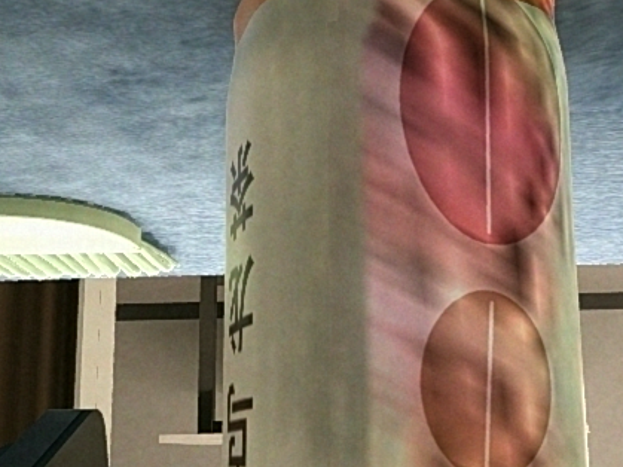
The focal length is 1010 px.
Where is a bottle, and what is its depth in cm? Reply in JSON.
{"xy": [469, 302], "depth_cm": 17.0}
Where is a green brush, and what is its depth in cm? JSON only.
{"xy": [28, 225], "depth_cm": 37.0}
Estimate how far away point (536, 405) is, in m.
0.17
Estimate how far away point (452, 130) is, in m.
0.17
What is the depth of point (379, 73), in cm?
17.3
